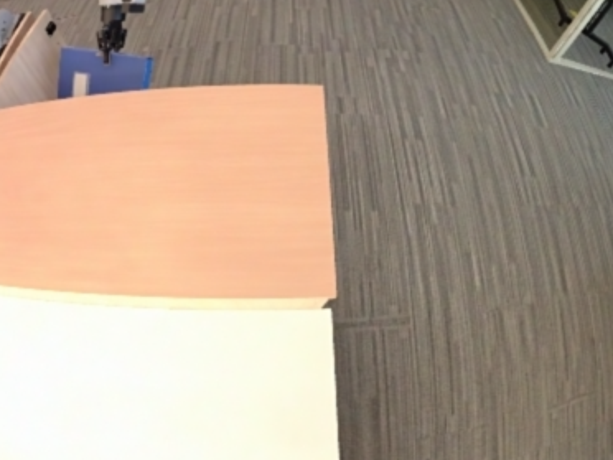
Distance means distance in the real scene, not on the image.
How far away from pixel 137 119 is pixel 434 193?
135.2 cm

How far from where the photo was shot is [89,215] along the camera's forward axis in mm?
583

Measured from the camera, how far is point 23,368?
610 mm

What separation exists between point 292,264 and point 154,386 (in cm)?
37.3

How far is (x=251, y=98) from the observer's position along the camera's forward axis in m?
0.680

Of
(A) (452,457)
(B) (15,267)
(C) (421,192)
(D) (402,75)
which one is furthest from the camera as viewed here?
(D) (402,75)

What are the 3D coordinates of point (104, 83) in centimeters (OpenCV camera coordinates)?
(-58.1, -41.1, 89.4)

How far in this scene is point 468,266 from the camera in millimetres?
1533

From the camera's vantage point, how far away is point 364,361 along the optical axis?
138.1 cm

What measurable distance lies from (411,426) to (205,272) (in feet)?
3.853

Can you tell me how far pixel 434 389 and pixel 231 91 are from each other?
1.319 metres

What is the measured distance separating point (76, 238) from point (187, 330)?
0.885ft

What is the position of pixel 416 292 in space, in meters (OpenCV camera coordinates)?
(0.454, 0.263, 1.483)

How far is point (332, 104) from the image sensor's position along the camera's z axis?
1766 millimetres

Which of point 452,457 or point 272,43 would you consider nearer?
point 452,457

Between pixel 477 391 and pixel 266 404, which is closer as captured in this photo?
pixel 266 404

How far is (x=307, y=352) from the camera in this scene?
67.6 cm

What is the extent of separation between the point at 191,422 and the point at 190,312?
0.711 ft

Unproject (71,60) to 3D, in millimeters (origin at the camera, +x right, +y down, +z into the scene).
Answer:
(-698, -489, 860)

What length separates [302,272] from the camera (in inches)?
22.70

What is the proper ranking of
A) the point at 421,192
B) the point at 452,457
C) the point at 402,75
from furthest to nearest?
the point at 402,75, the point at 421,192, the point at 452,457

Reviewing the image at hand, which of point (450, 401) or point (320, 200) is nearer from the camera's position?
point (320, 200)

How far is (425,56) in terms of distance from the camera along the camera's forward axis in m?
1.938
